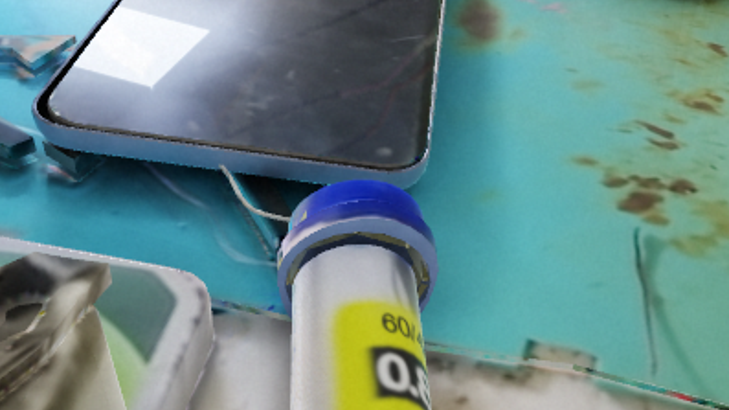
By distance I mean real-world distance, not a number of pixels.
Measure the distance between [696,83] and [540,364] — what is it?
116 mm

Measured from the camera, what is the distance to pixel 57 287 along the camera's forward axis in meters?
0.102

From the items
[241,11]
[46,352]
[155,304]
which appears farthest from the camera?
[241,11]

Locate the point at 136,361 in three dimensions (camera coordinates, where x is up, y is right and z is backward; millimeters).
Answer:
(-23, -33, -137)

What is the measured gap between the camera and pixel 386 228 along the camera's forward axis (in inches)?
5.43

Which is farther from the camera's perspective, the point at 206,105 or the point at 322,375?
the point at 206,105

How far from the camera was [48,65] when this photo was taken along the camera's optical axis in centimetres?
22.1

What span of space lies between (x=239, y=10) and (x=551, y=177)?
86 millimetres

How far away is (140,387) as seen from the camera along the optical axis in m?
0.133

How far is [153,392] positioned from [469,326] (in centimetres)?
5.5

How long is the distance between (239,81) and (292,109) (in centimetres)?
1.5

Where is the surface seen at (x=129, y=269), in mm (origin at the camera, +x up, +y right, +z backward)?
(-11, -39, -154)

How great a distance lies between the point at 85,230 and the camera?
175 millimetres

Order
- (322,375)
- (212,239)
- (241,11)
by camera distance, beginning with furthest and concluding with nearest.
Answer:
(241,11) → (212,239) → (322,375)

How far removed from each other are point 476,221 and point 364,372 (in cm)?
6.9

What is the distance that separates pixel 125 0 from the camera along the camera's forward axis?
21.7 cm

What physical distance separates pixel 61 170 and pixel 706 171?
0.462 ft

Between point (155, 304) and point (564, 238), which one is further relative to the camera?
point (564, 238)

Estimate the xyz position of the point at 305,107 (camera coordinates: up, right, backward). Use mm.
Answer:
(20, -12, -188)

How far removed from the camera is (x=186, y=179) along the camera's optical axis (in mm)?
189

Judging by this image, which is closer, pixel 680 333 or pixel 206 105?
pixel 680 333

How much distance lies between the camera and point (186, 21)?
0.697ft

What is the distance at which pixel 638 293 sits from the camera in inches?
6.50
